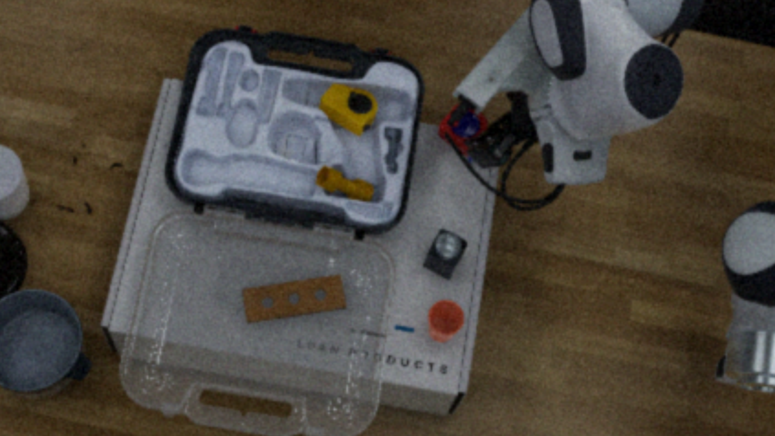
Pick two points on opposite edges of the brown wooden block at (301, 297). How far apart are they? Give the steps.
True span ≈ 11.5 cm
Edges: (243, 306), (344, 291)
Span in the image = √((344 − 243)² + (306 − 291)²) = 102 px
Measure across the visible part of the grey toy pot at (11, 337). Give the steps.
True span ≈ 12.9 cm
Edges: (17, 291), (45, 397)
Span in the image = √((45 − 17)² + (397 − 291)²) = 110 px
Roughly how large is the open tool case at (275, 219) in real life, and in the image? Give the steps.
True span ≈ 48.8 cm
Edges: (240, 432), (307, 36)
Span in the image = √((307 − 240)² + (432 − 36)²) = 402 px
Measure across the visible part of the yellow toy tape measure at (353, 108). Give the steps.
True span ≈ 6.6 cm
Edges: (326, 91), (373, 120)
Span in the image = √((373 − 326)² + (120 − 91)²) = 55 px
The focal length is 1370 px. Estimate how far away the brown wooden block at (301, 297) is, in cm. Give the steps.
Depth = focal length × true span ÷ span in the image = 1370 × 11.5 ÷ 102 = 154.5 cm
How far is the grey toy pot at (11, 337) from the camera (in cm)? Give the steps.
Depth = focal length × true span ÷ span in the image = 1370 × 12.9 ÷ 110 = 160.7 cm
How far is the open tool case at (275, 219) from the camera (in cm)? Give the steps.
Depth = focal length × true span ÷ span in the image = 1370 × 48.8 ÷ 402 = 166.3 cm
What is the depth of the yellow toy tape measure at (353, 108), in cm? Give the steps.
Depth = focal length × true span ÷ span in the image = 1370 × 6.6 ÷ 55 = 164.4 cm
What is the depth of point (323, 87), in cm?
165.7
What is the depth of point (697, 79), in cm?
184.5
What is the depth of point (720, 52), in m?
1.86
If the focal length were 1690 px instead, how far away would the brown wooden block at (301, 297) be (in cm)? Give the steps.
Depth = focal length × true span ÷ span in the image = 1690 × 11.5 ÷ 102 = 190.5 cm
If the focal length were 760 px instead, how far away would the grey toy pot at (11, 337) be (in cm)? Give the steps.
Depth = focal length × true span ÷ span in the image = 760 × 12.9 ÷ 110 = 89.1 cm
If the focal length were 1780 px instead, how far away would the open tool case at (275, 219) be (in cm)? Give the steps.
Depth = focal length × true span ÷ span in the image = 1780 × 48.8 ÷ 402 = 216.1 cm
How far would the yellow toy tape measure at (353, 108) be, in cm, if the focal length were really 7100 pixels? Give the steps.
Depth = focal length × true span ÷ span in the image = 7100 × 6.6 ÷ 55 = 852.0 cm
